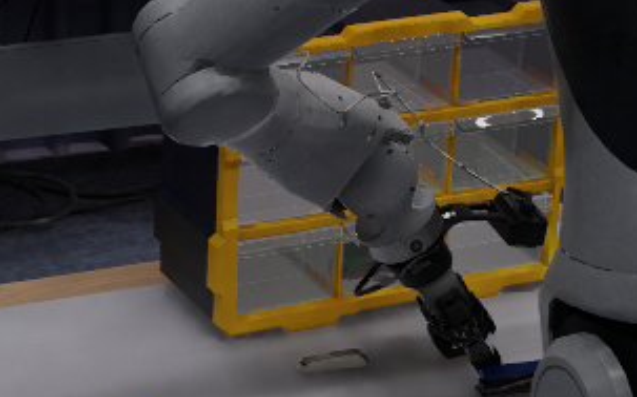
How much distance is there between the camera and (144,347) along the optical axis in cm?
280.8

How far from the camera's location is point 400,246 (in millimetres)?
2660

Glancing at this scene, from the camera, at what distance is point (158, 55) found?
2344mm

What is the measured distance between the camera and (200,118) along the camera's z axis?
2.34 metres

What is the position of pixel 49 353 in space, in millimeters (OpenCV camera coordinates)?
(-263, 152, 2786)

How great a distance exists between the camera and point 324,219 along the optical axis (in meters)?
2.83

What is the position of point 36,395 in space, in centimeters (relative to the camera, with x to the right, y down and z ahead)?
(-26.7, 18.7, 270.2)

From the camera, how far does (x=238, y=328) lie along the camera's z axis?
2821mm

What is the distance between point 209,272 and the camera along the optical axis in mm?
2796

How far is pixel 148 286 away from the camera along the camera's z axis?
9.643 feet

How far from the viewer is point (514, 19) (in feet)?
9.30
